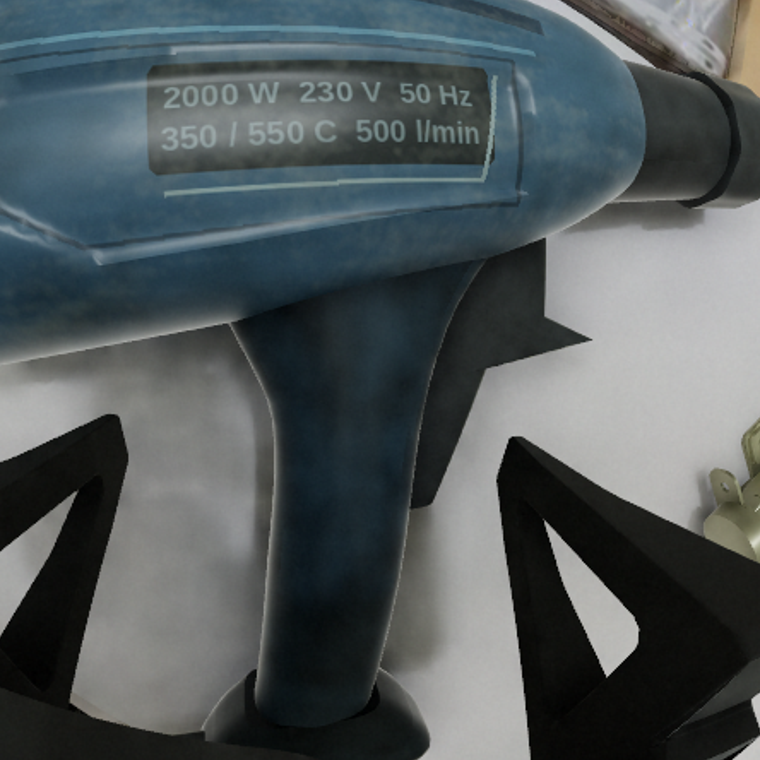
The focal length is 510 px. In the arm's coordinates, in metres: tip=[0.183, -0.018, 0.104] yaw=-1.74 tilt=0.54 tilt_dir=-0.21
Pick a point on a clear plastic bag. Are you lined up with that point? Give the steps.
Clear plastic bag: at (685, 11)
Going straight down, the gripper lands at: (312, 434)
Offset right in the image ≈ 0.184 m
Offset up in the image ≈ 0.208 m
Image right, in the arm's axes = (cos(yaw), sin(yaw)) = (cos(-1.74), sin(-1.74)) = (-0.168, -0.986)
Image up, in the arm's axes = (-sin(yaw), cos(yaw)) = (0.986, -0.168)
Move = offset right * image right + offset up * image up = 0.184 * (-0.168, -0.986) + 0.208 * (0.986, -0.168) = (0.174, -0.216) m
Target = tip + move = (0.183, -0.018) + (0.174, -0.216) = (0.357, -0.234) m
Distance to move = sqrt(0.174^2 + (-0.216)^2) = 0.277 m
Lined up (within 0.02 m)? 0.277 >= 0.02, so no
